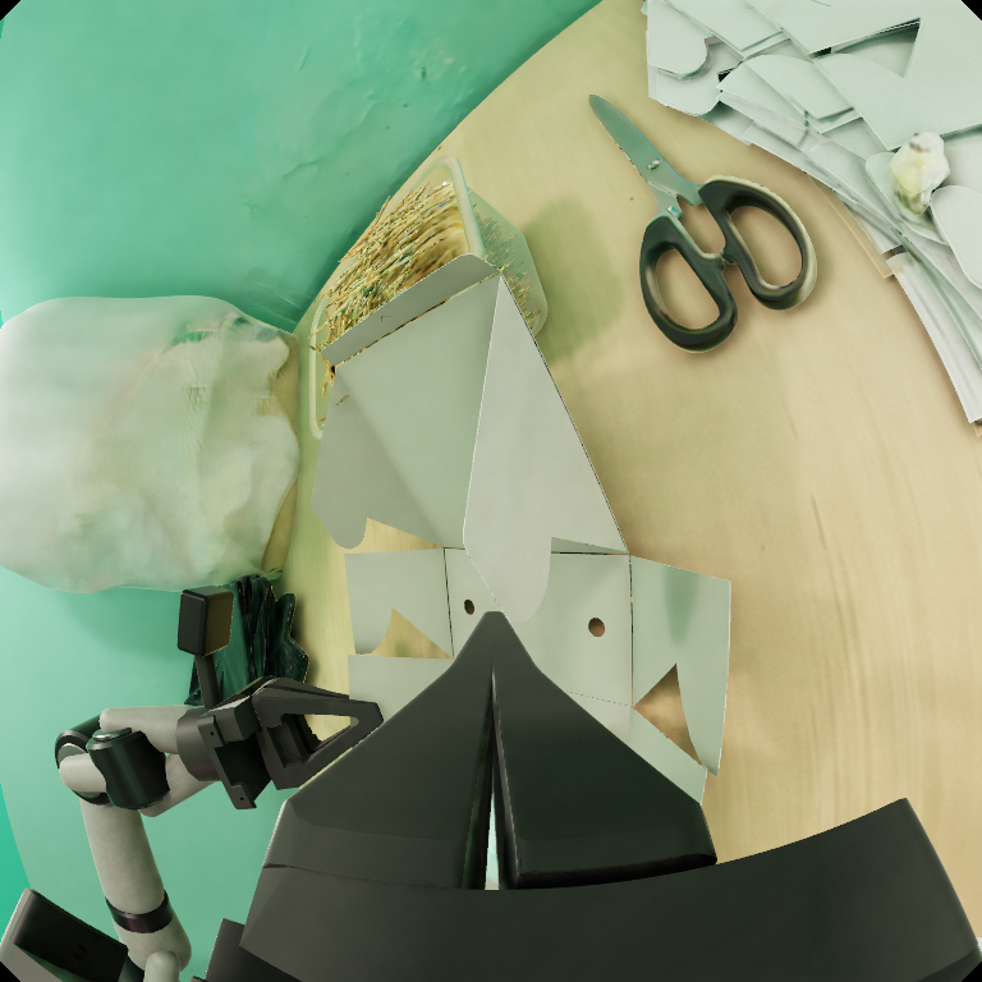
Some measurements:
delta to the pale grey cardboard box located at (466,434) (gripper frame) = left by 0.5 in / up by 0.7 in / forward by 4.3 in
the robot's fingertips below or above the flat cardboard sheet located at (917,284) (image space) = below
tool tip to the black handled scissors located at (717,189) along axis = 4.6 in
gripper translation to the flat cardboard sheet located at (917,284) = right by 6.0 in / up by 4.0 in / forward by 1.6 in
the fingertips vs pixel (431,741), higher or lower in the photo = higher
